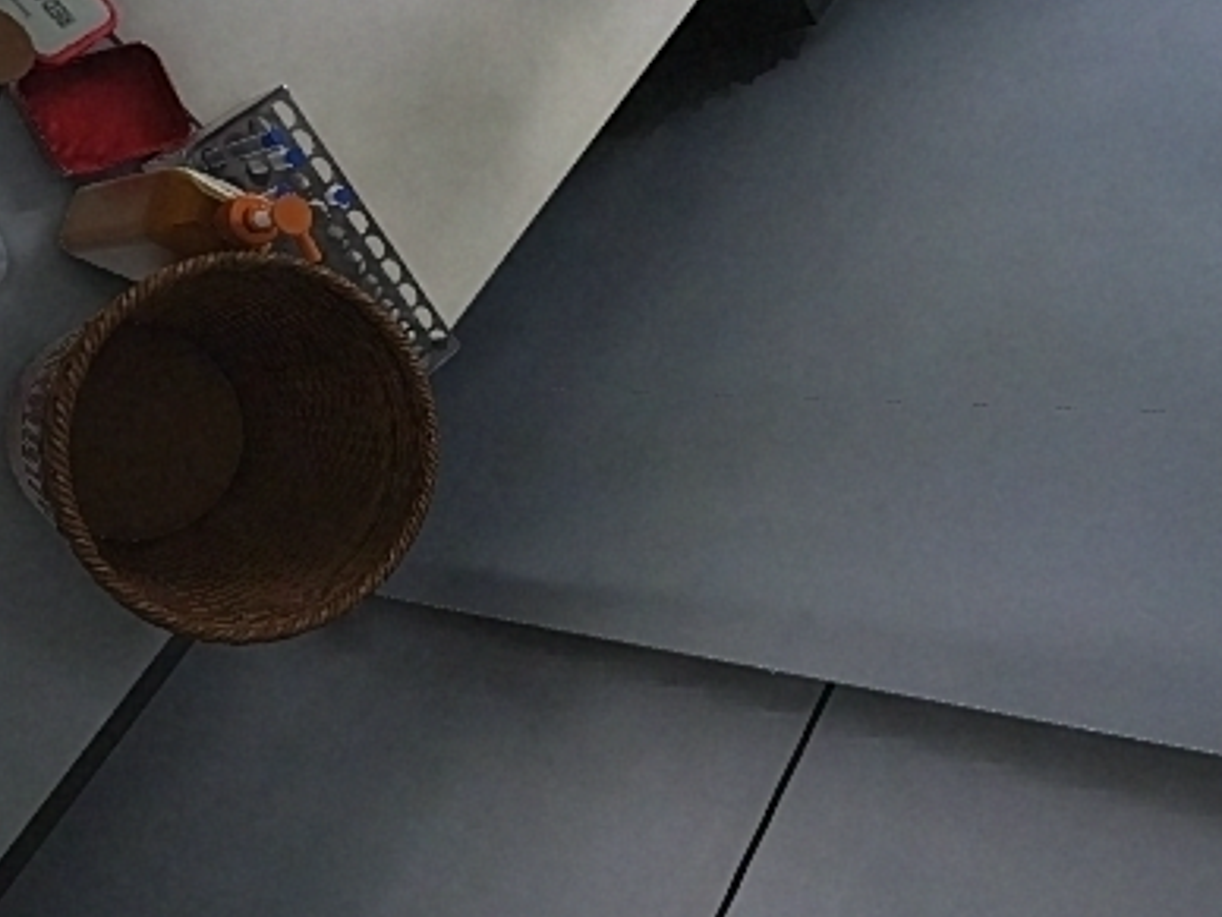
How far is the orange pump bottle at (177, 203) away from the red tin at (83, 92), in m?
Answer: 0.210 metres
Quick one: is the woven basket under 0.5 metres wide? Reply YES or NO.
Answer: YES
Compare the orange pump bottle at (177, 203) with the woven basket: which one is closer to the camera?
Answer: The orange pump bottle
